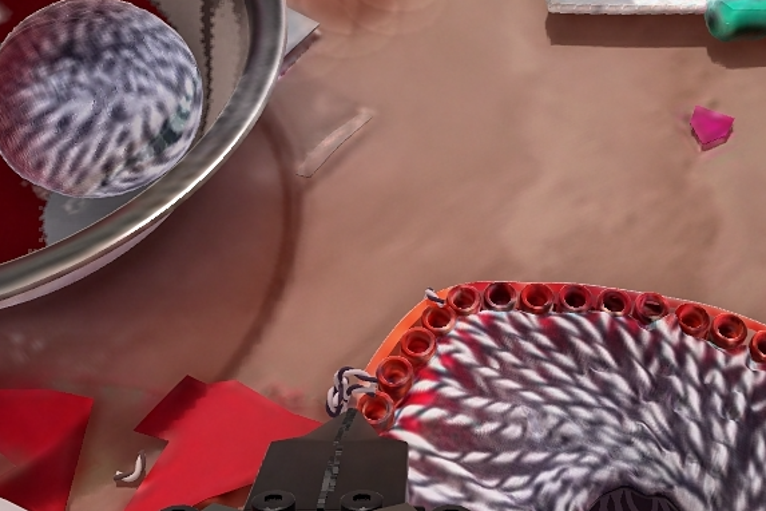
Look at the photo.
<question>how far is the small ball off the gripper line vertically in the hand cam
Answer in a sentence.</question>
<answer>Move 64 mm up.</answer>
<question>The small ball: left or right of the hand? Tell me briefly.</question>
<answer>Left.</answer>
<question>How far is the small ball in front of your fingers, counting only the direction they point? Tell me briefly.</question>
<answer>Around 28 mm to go.</answer>
